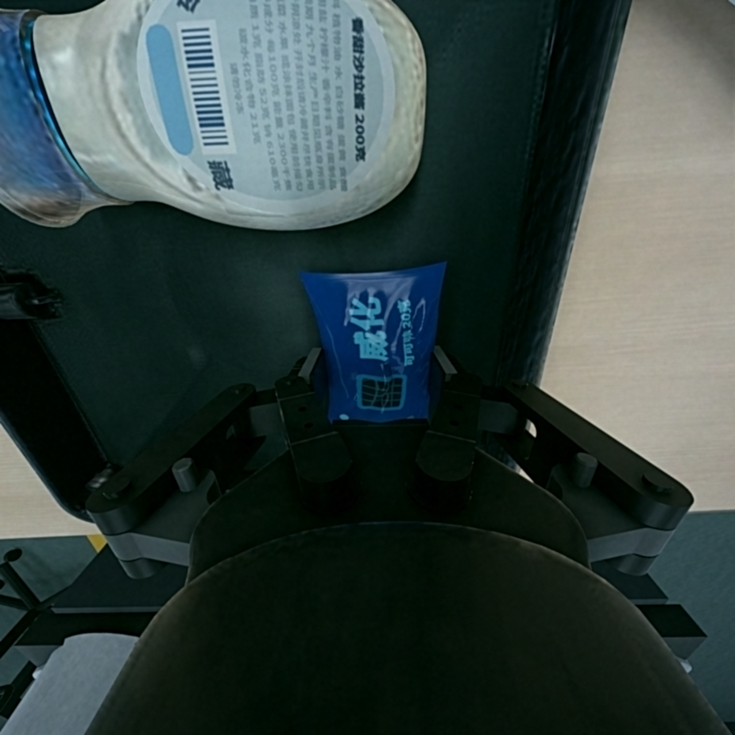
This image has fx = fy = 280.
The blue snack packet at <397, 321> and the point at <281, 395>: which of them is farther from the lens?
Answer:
That's the blue snack packet at <397, 321>.
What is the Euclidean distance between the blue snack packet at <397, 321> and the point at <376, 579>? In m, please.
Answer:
My estimate is 0.117 metres.
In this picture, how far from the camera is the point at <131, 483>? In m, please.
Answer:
Close to 0.066 metres.
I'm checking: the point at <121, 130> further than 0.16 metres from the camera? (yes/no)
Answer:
no
